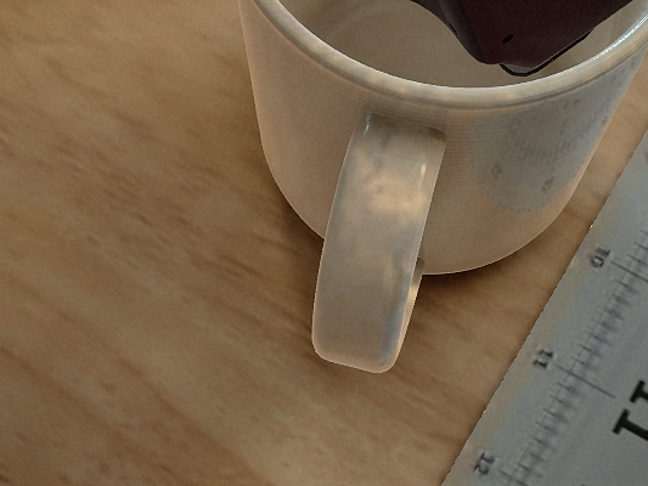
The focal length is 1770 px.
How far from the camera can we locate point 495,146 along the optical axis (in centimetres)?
29.2

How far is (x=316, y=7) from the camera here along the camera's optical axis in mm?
374

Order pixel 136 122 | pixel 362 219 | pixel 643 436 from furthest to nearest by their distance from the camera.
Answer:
pixel 136 122, pixel 643 436, pixel 362 219

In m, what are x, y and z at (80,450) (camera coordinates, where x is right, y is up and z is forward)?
(-0.048, -0.041, 0.351)

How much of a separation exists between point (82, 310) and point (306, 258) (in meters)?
0.047

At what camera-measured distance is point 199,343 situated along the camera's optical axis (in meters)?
0.360

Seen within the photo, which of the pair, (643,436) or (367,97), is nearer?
(367,97)

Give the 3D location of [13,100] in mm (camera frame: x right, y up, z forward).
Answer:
(-66, 31, 379)

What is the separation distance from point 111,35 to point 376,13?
2.28 inches

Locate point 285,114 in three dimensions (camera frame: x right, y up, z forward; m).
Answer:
(-0.007, 0.023, 0.315)

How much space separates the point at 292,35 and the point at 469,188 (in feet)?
0.172

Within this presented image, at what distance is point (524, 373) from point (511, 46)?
17.8 centimetres

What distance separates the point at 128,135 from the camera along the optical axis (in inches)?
14.82

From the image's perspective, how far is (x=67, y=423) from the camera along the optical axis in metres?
0.353

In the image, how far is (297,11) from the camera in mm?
366

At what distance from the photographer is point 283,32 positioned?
10.86 inches

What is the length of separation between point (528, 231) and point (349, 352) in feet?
0.217

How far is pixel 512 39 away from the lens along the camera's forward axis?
184mm

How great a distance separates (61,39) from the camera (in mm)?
385

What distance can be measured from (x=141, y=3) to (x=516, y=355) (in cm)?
11.3

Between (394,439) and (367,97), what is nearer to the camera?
(367,97)

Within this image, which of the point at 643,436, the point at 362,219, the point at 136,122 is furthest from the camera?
the point at 136,122
